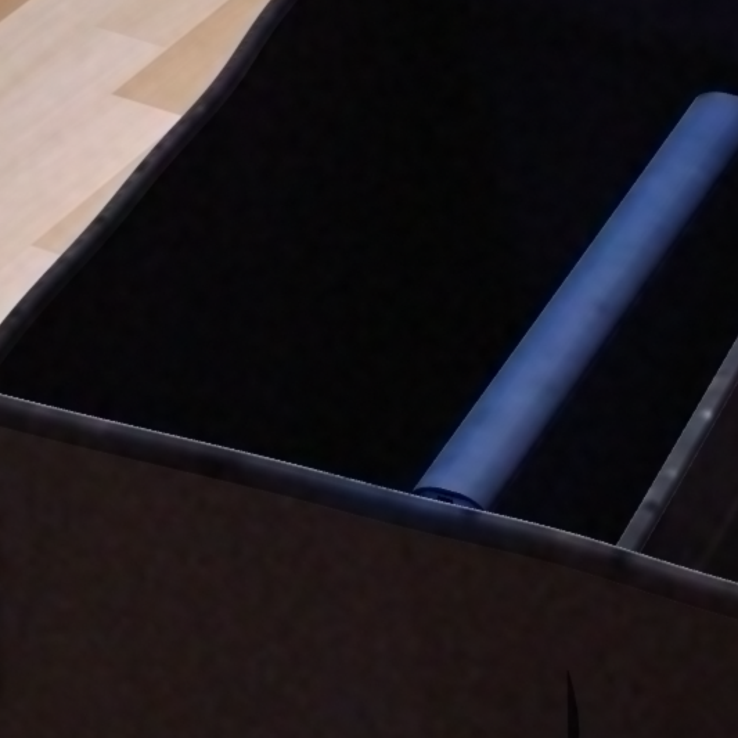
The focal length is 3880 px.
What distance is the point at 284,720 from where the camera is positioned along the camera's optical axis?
3.133 feet

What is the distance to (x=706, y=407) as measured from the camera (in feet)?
3.161

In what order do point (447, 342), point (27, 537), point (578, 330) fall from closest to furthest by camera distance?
point (27, 537)
point (578, 330)
point (447, 342)

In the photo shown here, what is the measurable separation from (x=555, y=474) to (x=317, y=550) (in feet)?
0.414

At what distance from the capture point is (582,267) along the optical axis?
1.064 m

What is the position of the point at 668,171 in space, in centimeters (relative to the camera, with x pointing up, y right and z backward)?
(5.6, 8.5, -110.4)

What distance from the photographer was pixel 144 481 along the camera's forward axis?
36.75 inches

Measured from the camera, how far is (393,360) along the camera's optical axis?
1273mm

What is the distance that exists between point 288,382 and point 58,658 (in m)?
0.209

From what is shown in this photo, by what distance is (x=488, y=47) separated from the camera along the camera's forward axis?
122.3 cm

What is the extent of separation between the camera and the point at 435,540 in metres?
0.893

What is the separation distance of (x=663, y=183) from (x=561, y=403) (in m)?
0.109

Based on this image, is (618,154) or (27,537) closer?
(27,537)

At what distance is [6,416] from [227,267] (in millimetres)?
160

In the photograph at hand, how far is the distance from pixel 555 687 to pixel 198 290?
0.219 m

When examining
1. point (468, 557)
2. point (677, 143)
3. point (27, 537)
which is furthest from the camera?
point (677, 143)

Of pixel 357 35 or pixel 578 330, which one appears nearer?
pixel 578 330

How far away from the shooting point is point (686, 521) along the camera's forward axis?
95.2 cm

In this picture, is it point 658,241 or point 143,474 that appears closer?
point 143,474

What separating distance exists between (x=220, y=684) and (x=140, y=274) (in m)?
0.130

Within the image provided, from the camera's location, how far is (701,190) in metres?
1.100

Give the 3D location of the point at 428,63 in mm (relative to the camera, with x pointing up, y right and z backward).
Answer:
(98, 19, -1237)

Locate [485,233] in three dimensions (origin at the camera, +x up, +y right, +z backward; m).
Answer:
(0.044, 0.038, -1.260)
